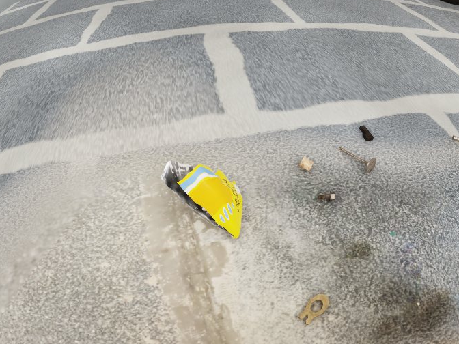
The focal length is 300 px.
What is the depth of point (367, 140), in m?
0.660
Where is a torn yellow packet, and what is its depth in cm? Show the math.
Position in the image: (227, 209)
Opposite edges: (167, 163), (241, 216)
Apparent size = sqrt((241 - 167)^2 + (216 - 163)^2) = 91 px
Physical size ≈ 14.4 cm
Depth = focal length * physical size / apparent size = 300 * 14.4 / 91 = 47.5 cm
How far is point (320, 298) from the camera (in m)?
0.394
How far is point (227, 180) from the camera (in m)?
0.482
